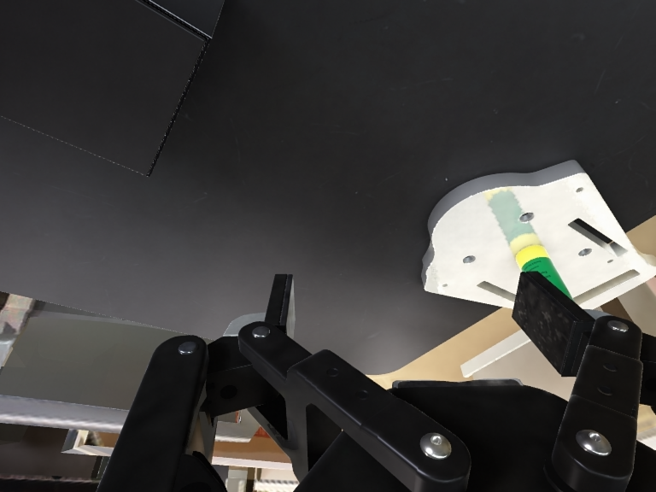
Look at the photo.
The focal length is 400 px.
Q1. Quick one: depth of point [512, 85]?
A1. I'd say 0.291 m.

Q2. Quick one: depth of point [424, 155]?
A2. I'd say 0.333 m.

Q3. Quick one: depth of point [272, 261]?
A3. I'd say 0.425 m.

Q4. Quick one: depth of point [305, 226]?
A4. I'd say 0.388 m.

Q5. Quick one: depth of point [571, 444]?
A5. I'd say 0.068 m.

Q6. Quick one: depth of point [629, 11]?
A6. I'd say 0.257 m.

